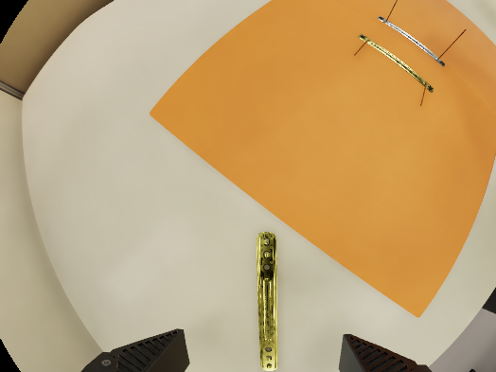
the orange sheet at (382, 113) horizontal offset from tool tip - 4.2 in to the right
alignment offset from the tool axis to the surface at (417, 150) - 5.6 in to the right, 5.4 in up
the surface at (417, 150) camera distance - 6.9 in
